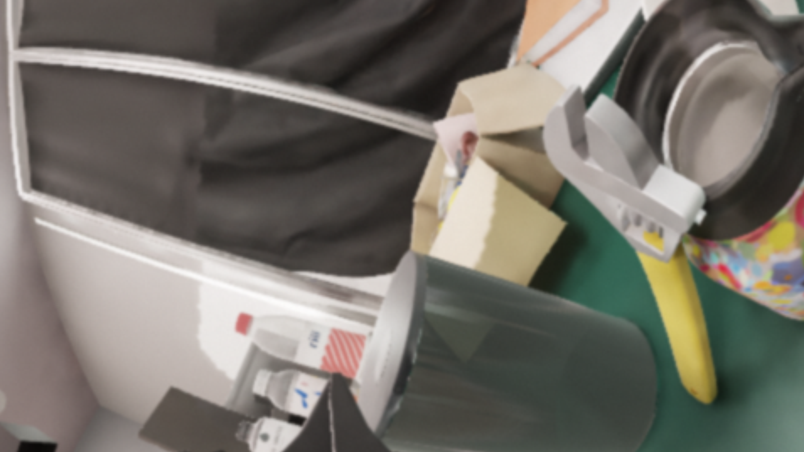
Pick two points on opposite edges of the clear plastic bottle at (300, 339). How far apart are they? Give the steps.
Actual size ≈ 6.0 cm
Edges: (295, 362), (306, 320)
Size in pixels = sqrt((306 - 295)^2 + (362 - 320)^2) = 43 px
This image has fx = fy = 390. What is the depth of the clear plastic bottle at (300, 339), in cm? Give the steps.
Distance from the camera = focal length * actual size / size in pixels = 390 * 6.0 / 43 = 54.4 cm
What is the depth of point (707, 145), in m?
0.139
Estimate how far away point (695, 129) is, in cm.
13.6
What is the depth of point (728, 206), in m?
0.073
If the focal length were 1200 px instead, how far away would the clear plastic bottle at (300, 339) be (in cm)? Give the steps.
Distance from the camera = focal length * actual size / size in pixels = 1200 * 6.0 / 43 = 167.4 cm
